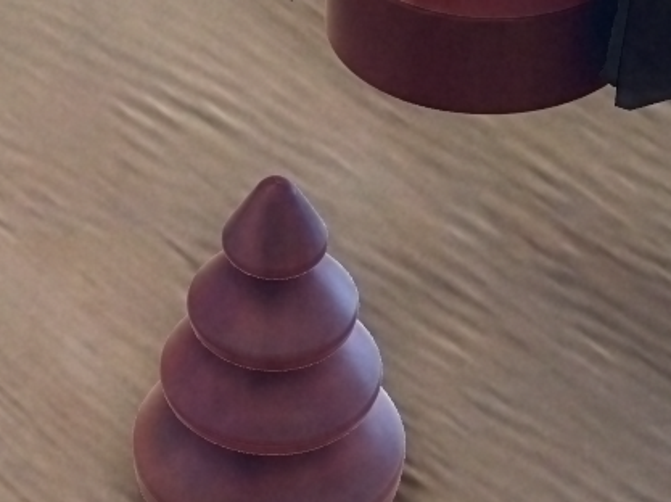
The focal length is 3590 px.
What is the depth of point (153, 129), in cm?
51.3
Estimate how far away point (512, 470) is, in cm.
46.4
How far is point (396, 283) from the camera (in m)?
0.49
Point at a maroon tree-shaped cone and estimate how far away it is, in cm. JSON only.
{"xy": [250, 435], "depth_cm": 43.7}
